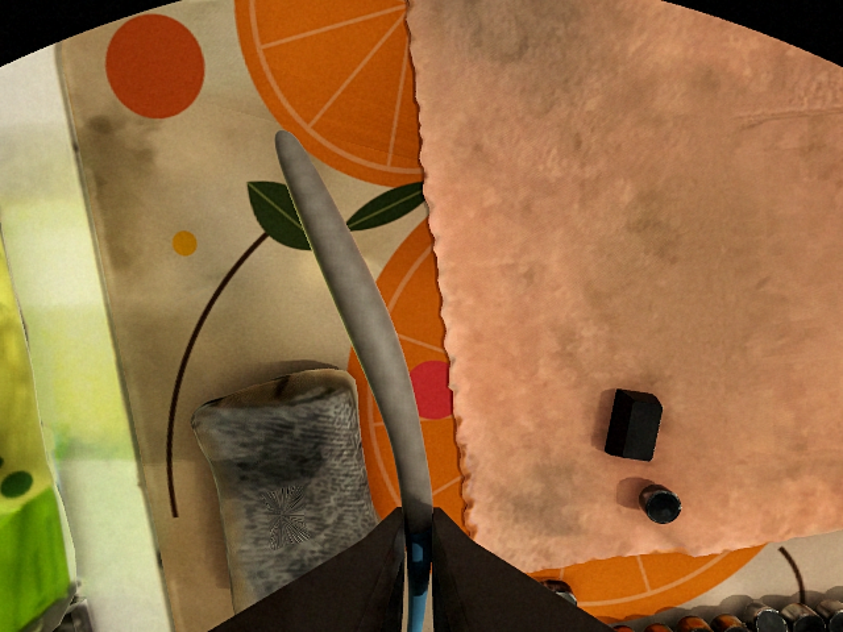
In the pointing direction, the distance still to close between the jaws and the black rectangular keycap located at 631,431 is 5.2 centimetres.
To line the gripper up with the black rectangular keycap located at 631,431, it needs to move 9.7 centimetres right.
